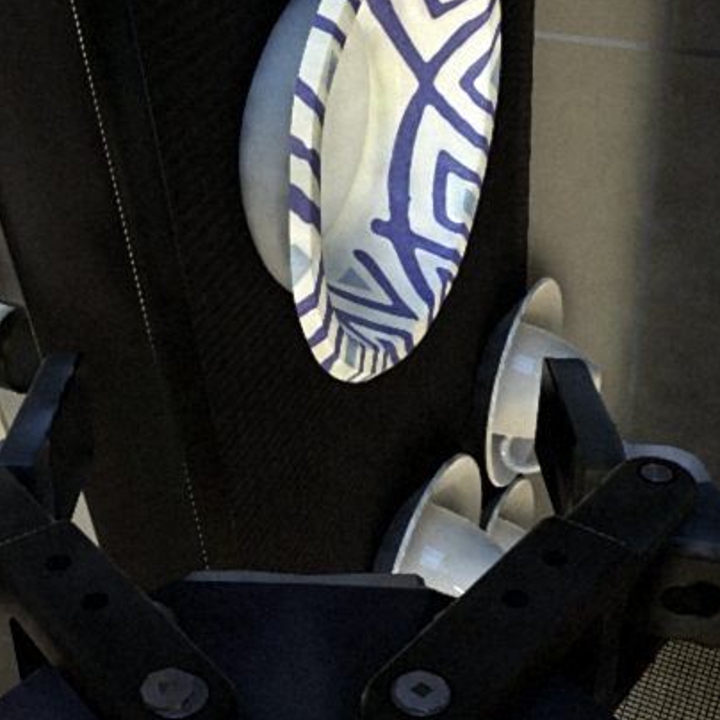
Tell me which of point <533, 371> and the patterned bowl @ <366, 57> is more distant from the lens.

point <533, 371>

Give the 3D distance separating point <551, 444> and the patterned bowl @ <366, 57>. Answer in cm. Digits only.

22.5

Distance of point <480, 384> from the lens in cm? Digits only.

57.3

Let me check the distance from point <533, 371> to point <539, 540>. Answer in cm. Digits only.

44.7

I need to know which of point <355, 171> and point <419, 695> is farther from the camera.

point <355, 171>

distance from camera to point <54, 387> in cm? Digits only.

17.8

